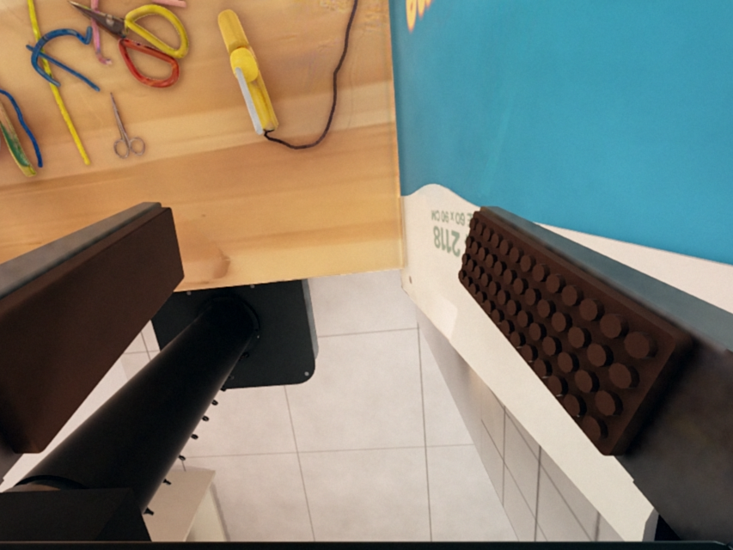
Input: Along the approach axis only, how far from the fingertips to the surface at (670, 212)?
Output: 0.038 m
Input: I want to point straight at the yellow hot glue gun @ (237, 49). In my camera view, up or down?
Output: up
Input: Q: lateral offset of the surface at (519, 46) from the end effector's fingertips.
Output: right 0.127 m
